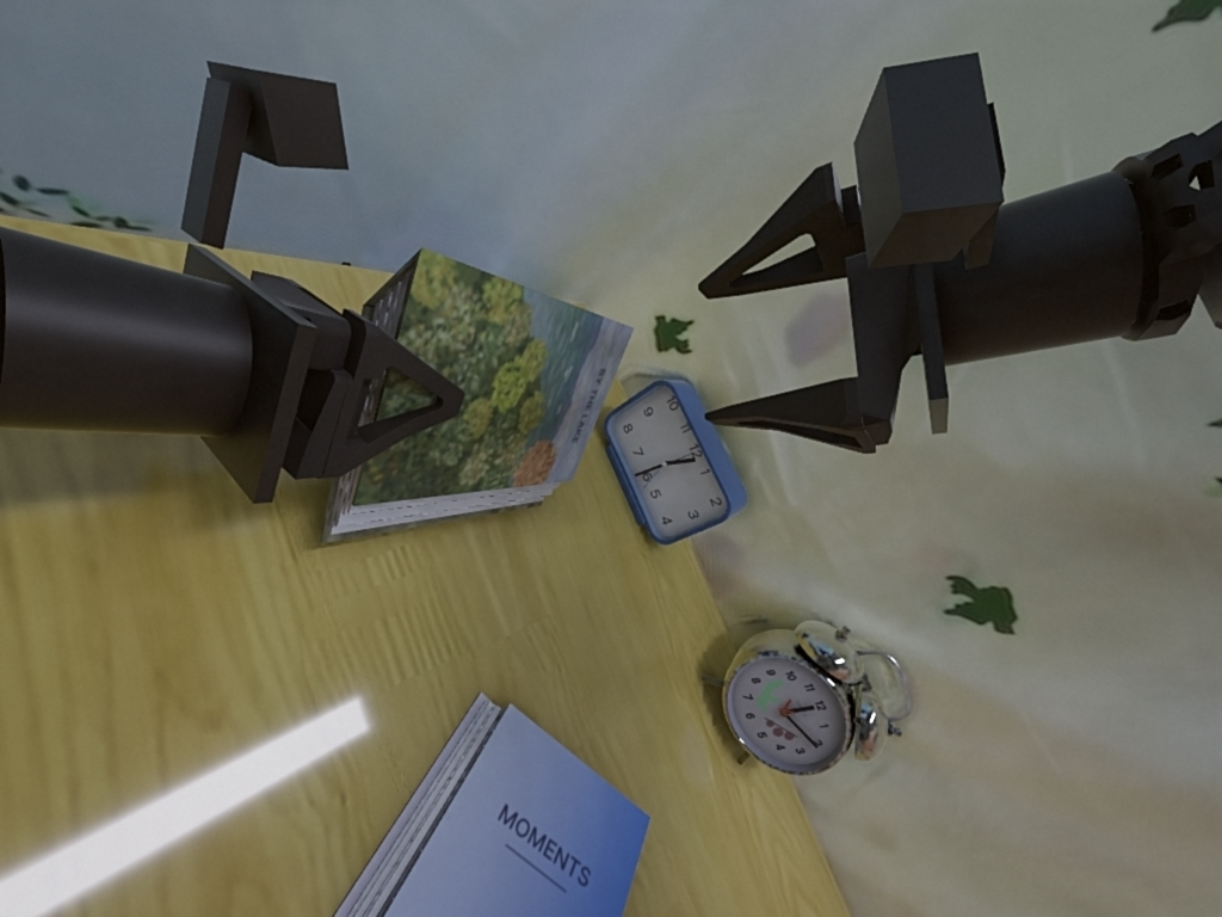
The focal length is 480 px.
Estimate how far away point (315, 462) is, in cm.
18.9
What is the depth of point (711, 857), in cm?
37.8
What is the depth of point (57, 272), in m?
0.13
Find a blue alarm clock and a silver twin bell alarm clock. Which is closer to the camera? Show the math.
Blue alarm clock: at (653, 454), depth ≈ 47.3 cm
Silver twin bell alarm clock: at (788, 685), depth ≈ 40.8 cm
Comparison: 40.8 < 47.3
Answer: silver twin bell alarm clock
